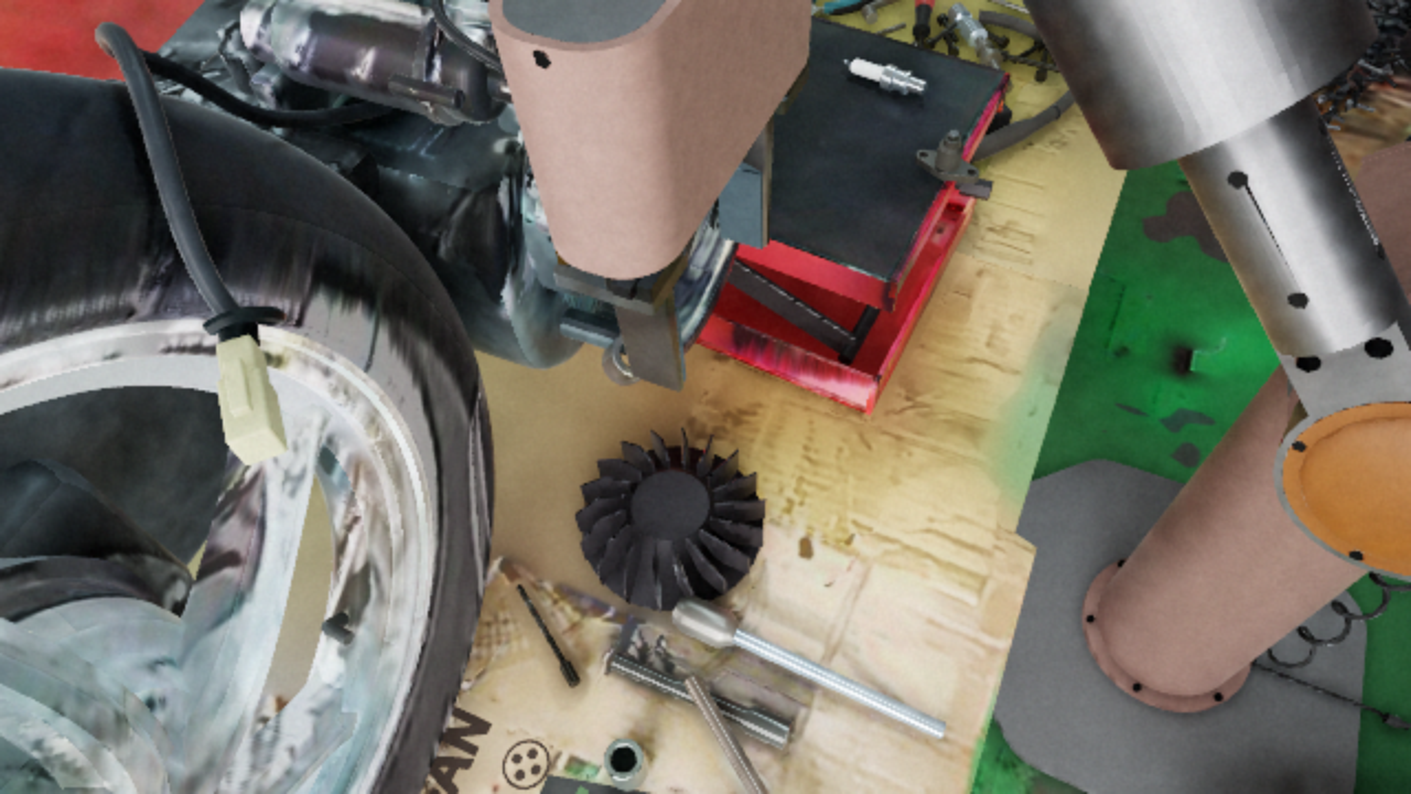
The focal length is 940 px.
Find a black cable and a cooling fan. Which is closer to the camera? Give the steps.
Black cable: at (265, 437), depth: about 24.2 cm
Cooling fan: at (666, 512), depth: about 61.8 cm
Depths: 24.2 < 61.8
Closer to the camera: black cable
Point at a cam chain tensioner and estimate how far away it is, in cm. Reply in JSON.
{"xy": [946, 162], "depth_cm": 61.0}
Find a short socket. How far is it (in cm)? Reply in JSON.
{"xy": [625, 777], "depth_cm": 52.8}
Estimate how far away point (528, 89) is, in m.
0.244
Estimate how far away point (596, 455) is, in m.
0.683
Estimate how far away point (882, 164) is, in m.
0.632
